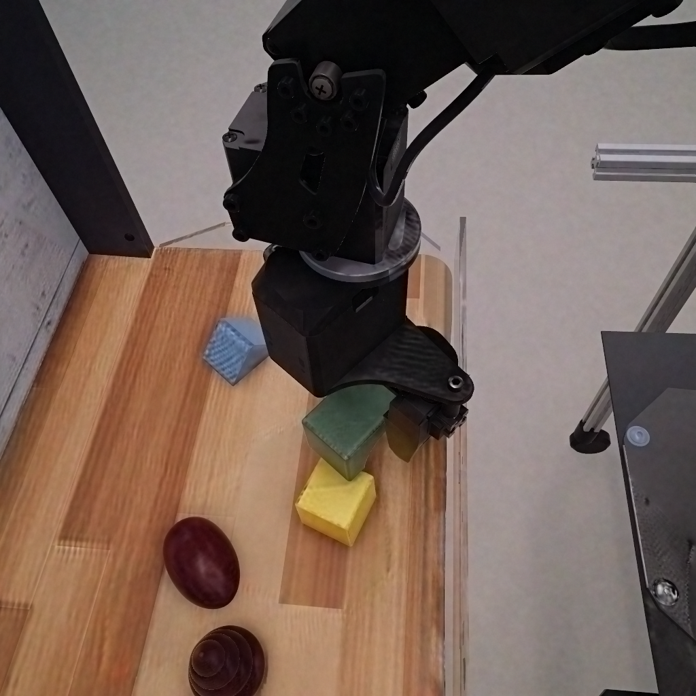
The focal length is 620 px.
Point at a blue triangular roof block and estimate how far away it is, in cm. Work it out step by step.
Pixel: (238, 356)
Opposite edges: (214, 369), (257, 323)
Apparent size = √((257 - 214)² + (369 - 323)²) = 63 px
Actual size ≈ 3.9 cm
Distance from the camera = focal length · actual size / apparent size = 620 · 3.9 / 63 = 38.4 cm
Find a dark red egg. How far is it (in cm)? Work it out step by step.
Pixel: (214, 573)
Opposite edges: (180, 520), (223, 606)
Apparent size = √((223 - 180)² + (606 - 520)²) = 96 px
Actual size ≈ 4.7 cm
Distance from the camera = focal length · actual size / apparent size = 620 · 4.7 / 96 = 30.4 cm
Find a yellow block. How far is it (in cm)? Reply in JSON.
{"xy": [327, 490], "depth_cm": 29.5}
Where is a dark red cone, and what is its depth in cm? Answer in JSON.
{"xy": [234, 655], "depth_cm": 25.3}
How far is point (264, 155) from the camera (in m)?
0.150
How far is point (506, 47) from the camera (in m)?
0.096
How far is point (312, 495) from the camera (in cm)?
29.4
